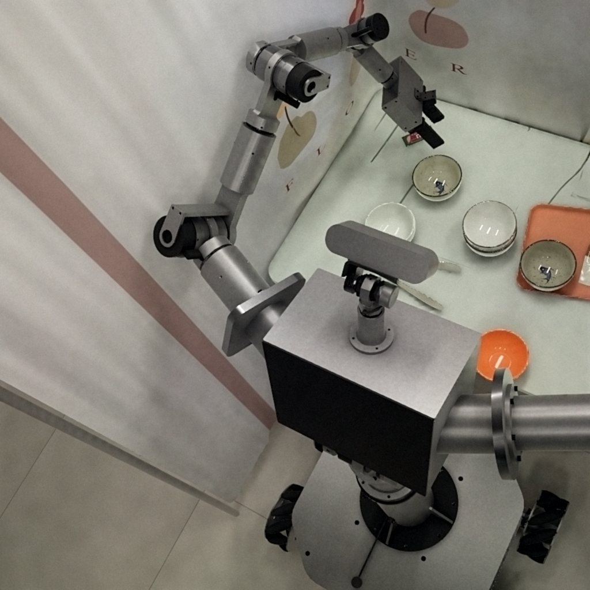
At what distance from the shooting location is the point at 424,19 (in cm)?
168.2

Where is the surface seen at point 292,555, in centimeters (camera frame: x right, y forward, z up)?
(-0.8, 228.9, -77.6)

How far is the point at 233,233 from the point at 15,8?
56.4 centimetres

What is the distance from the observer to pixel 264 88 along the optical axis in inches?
51.82

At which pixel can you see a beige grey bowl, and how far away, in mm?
(447, 173), 1821 mm

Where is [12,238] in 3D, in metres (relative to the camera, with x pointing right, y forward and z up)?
(-0.419, 1.140, 0.084)

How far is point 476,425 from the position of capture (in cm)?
113.0

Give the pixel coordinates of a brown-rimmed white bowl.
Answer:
[480,225]

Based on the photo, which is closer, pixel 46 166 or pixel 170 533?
pixel 46 166

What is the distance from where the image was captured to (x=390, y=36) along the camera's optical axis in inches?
70.47

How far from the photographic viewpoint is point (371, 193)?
73.59 inches

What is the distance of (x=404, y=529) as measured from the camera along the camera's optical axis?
192.8 centimetres

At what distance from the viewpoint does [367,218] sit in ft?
5.825

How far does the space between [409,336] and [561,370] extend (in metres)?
0.579

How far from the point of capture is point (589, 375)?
61.69 inches

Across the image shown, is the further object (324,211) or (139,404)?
(324,211)

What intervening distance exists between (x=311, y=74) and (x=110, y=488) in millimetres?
1716

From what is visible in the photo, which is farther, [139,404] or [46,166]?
[139,404]

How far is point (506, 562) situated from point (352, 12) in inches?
59.75
